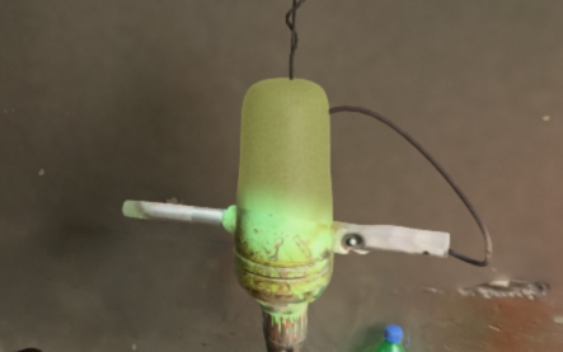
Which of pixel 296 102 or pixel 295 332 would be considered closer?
pixel 296 102

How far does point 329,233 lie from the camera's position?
0.876 meters

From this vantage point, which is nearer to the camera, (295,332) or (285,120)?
(285,120)

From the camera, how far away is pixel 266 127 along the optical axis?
820 mm

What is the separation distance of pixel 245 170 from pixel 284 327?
0.773 feet

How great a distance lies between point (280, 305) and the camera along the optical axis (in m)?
0.887

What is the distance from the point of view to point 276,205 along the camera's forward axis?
0.836 metres

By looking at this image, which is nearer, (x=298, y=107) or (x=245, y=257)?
(x=298, y=107)

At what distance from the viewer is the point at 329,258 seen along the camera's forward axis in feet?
2.915

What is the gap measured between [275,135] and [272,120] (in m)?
0.018

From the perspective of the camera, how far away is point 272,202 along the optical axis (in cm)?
83.6

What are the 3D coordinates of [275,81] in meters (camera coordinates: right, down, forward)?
(-0.008, -0.112, 0.843)

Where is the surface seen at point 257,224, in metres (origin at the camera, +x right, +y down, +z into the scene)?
(-0.029, 0.059, 0.849)

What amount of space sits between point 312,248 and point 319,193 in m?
0.068

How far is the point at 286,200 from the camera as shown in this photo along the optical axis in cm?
83.4

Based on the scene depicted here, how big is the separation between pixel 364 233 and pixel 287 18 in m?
0.274

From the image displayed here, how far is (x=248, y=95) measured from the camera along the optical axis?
2.766ft
